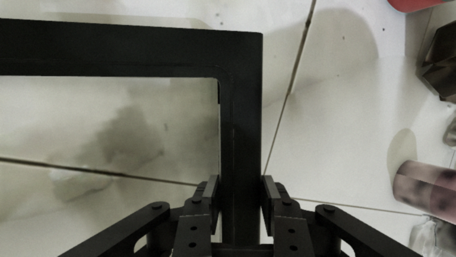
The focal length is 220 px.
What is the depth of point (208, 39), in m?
0.122
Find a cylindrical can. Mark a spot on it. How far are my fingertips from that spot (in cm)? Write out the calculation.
Where the fingertips would meet: pixel (240, 192), depth: about 14.8 cm
Cylindrical can: pixel (416, 190), depth: about 30.7 cm
Ahead = object depth - fingertip depth = 30.7 - 14.8 = 15.9 cm
Right of the fingertips: about 25.3 cm
Down from the fingertips: about 4.4 cm
Straight-line distance = sqrt(ahead^2 + right^2 + down^2) = sqrt(15.9^2 + 25.3^2 + 4.4^2) = 30.2 cm
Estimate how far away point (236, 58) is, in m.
0.127
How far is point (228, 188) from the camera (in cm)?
13.7
